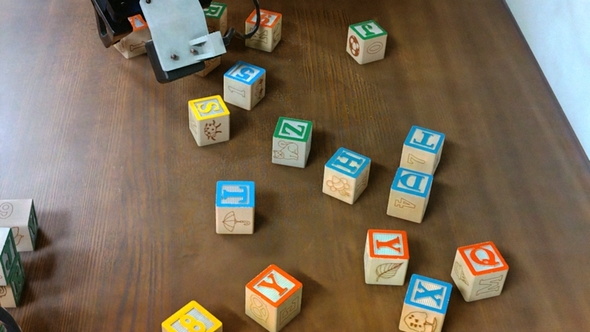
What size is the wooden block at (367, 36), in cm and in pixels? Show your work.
Physical span ≈ 4.6 cm
Opposite edges: (364, 63), (369, 20)
Span in the image = √((369 - 364)² + (63 - 20)²) = 43 px
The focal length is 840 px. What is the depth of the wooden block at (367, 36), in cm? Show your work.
Distance from the camera = focal length · physical span / span in the image = 840 · 4.6 / 43 = 89.9 cm
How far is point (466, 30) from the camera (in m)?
0.928
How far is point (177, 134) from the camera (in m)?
0.767
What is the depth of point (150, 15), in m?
0.745
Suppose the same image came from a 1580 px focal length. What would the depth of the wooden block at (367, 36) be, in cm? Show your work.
Distance from the camera = focal length · physical span / span in the image = 1580 · 4.6 / 43 = 169.0 cm
